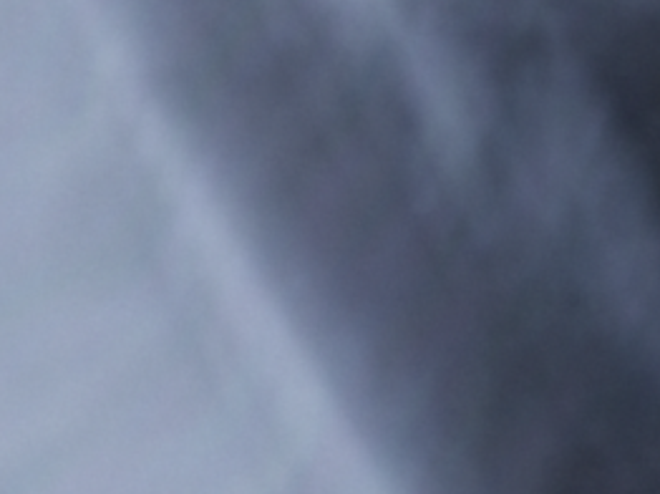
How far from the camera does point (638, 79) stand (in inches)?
3.09

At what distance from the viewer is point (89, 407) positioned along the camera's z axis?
77 millimetres

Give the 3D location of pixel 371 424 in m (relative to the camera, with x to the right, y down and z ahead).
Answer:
(0.002, 0.007, 0.073)

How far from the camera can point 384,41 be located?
0.079m

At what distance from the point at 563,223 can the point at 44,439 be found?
2.3 centimetres

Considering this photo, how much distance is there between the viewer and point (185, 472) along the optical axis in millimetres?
76

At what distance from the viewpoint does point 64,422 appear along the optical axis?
7.7 cm

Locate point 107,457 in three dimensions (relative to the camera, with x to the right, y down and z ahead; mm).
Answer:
(-9, 9, 77)

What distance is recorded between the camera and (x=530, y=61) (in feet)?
0.259

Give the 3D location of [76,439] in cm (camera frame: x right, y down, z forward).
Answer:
(-1.0, 0.8, 7.7)

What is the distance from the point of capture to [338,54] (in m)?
0.079

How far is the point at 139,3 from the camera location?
77mm

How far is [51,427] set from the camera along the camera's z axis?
78 millimetres
